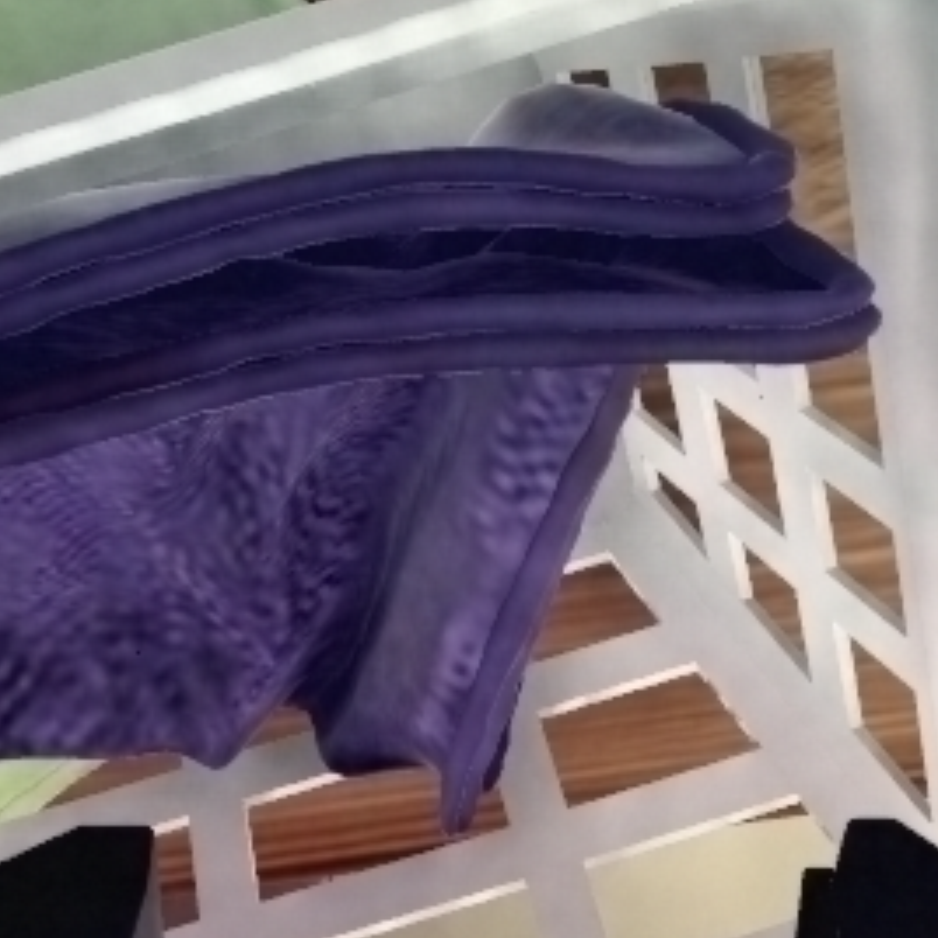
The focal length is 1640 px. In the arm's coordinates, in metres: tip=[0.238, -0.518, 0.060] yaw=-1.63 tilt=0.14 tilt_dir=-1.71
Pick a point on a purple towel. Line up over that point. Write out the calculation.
Purple towel: at (124, 523)
Going straight down, the gripper lands at: (375, 438)
Error right in the image ≈ -0.025 m
Error up in the image ≈ -0.003 m
Image right, in the arm's axes = (cos(yaw), sin(yaw)) = (cos(-1.63), sin(-1.63)) = (-0.059, -0.998)
Image up, in the arm's axes = (-sin(yaw), cos(yaw)) = (0.998, -0.059)
Move = error right × image right + error up × image up = -0.025 × (-0.059, -0.998) + (-0.003) × (0.998, -0.059) = (-0.002, 0.025) m
Goal = tip + move = (0.238, -0.518) + (-0.002, 0.025) = (0.236, -0.493) m
Length of the move = √((-0.002)² + 0.025²) = 0.025 m
Already lined up (within 0.02 m)? 0.025 ≥ 0.02, so no
